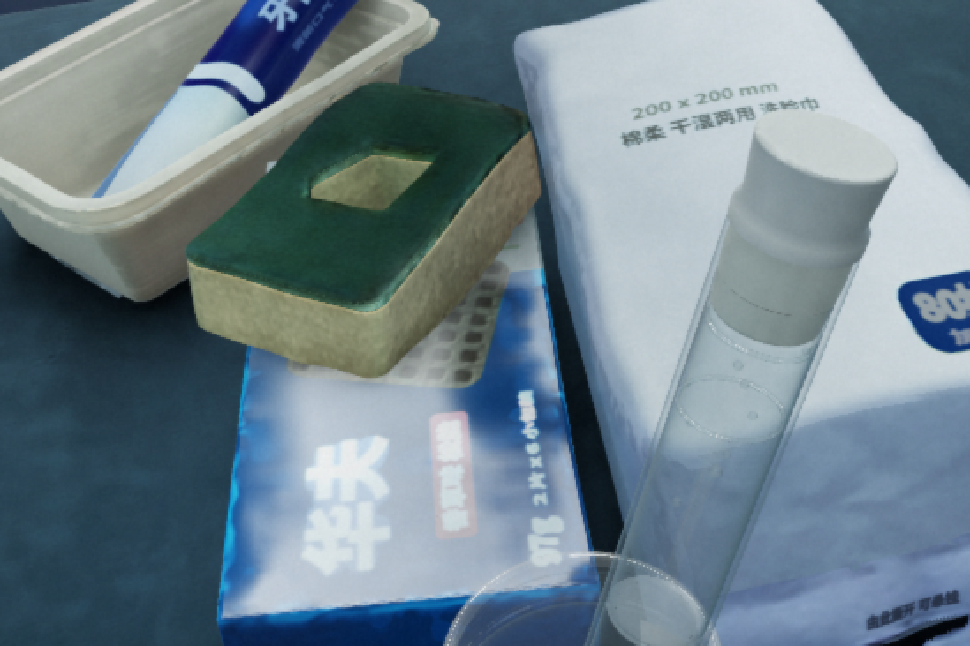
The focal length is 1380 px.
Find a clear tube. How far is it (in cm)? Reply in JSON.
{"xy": [642, 604], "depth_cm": 23.2}
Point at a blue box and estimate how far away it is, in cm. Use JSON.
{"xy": [357, 574], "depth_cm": 34.2}
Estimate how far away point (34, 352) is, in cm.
51.0
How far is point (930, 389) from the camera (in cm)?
32.1
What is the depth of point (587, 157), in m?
0.41
